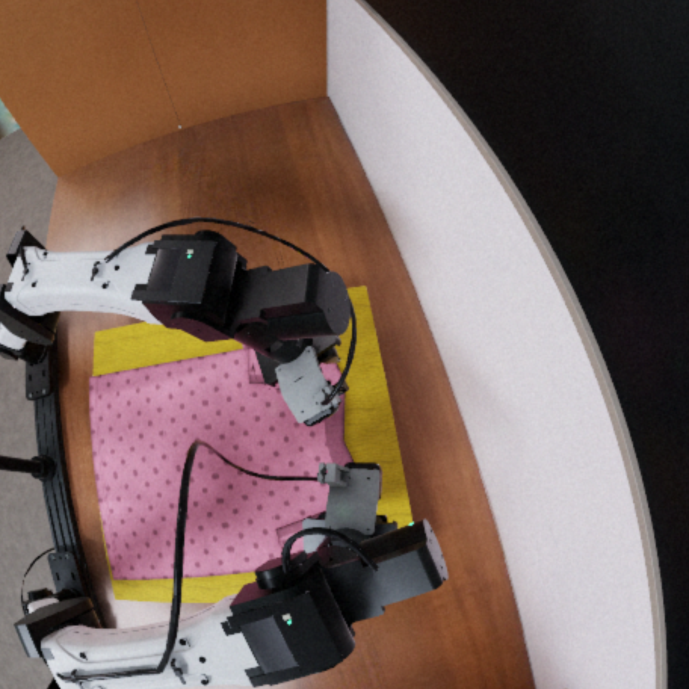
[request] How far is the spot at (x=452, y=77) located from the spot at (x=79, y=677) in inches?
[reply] Somewhere around 26.1 inches.
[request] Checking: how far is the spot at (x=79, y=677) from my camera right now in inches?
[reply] 6.1 inches.
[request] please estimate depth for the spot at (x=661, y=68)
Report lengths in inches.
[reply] Close to 5.0 inches.
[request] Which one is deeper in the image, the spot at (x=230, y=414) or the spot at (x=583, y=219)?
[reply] The spot at (x=230, y=414).
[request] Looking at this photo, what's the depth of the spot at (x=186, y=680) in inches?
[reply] It's 6.9 inches away.
